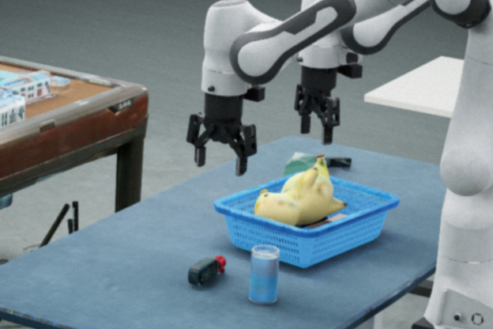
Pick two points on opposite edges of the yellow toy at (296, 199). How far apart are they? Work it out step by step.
Actual size ≈ 10.2 cm
Opposite edges: (287, 180), (308, 223)
Apparent size = √((308 - 287)² + (223 - 180)²) = 48 px
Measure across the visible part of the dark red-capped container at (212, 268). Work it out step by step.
Actual size ≈ 4.7 cm
Opposite edges: (197, 261), (209, 281)
Apparent size = √((209 - 197)² + (281 - 261)²) = 23 px
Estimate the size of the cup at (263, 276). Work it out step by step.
Actual size ≈ 11.6 cm
Opposite edges: (262, 304), (266, 245)
Apparent size = √((266 - 262)² + (304 - 245)²) = 59 px
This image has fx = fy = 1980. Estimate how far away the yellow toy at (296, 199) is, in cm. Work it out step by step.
Depth = focal length · actual size / apparent size = 1980 · 10.2 / 48 = 420.8 cm
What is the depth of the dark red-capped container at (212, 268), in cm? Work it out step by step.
Depth = focal length · actual size / apparent size = 1980 · 4.7 / 23 = 404.6 cm
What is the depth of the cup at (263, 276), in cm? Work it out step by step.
Depth = focal length · actual size / apparent size = 1980 · 11.6 / 59 = 389.3 cm
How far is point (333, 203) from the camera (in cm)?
422.1
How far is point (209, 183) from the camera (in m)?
4.561
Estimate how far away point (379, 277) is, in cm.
404.0
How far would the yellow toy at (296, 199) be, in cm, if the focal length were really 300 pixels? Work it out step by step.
Depth = focal length · actual size / apparent size = 300 · 10.2 / 48 = 63.8 cm
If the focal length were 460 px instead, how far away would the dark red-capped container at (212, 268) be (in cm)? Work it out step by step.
Depth = focal length · actual size / apparent size = 460 · 4.7 / 23 = 94.0 cm
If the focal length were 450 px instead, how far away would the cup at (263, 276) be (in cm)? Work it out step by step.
Depth = focal length · actual size / apparent size = 450 · 11.6 / 59 = 88.5 cm
